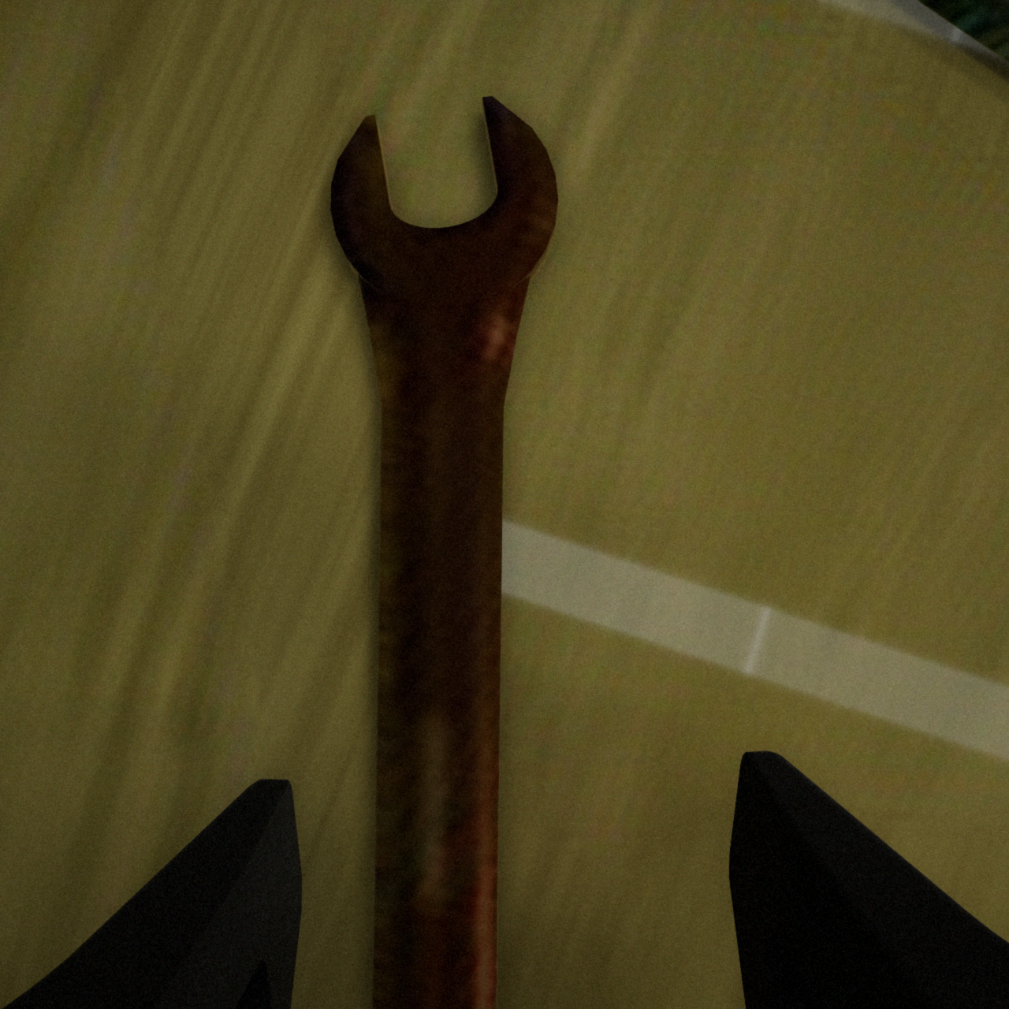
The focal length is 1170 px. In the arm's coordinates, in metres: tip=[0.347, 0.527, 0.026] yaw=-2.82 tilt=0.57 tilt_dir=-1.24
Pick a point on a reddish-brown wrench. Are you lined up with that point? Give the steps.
Reddish-brown wrench: pixel (414, 299)
Spot straight below the gripper: (513, 760)
Error right in the image ≈ -0.012 m
Error up in the image ≈ 0.055 m
Image right, in the arm's axes = (cos(yaw), sin(yaw)) = (cos(-2.82), sin(-2.82)) = (-0.949, -0.316)
Image up, in the arm's axes = (-sin(yaw), cos(yaw)) = (0.316, -0.949)
Move = error right · image right + error up · image up = -0.012 · (-0.949, -0.316) + 0.055 · (0.316, -0.949) = (0.029, -0.048) m
Goal = tip + move = (0.347, 0.527) + (0.029, -0.048) = (0.376, 0.479) m
Distance to move = √(0.029² + (-0.048)²) = 0.056 m
Lined up (within 0.02 m)? 0.056 ≥ 0.02, so no
